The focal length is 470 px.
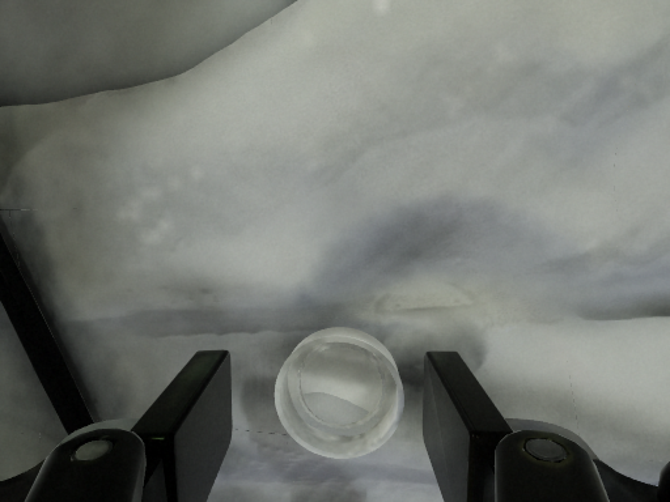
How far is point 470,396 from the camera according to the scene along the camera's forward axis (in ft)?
0.267

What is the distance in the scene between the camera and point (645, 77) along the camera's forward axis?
83 mm

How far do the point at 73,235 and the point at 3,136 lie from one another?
35mm

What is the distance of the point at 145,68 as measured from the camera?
4.99 inches

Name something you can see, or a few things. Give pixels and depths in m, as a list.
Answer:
- clear round lid (377, 377): 0.116 m

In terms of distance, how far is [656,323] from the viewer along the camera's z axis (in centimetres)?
11.2

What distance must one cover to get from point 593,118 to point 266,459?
0.113 m

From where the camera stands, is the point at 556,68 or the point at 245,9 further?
the point at 245,9

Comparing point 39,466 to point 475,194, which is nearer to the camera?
point 39,466

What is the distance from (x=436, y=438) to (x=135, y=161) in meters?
0.090

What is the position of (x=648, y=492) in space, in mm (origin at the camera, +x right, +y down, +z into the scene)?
(41, 32, 62)

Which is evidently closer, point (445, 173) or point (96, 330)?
point (445, 173)

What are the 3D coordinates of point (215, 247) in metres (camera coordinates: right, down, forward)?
(-0.027, -0.001, 0.107)

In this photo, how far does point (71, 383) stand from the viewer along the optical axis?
0.409 feet

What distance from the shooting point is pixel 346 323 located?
0.118m

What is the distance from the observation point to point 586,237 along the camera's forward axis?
92mm

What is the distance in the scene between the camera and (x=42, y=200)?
11.6 centimetres
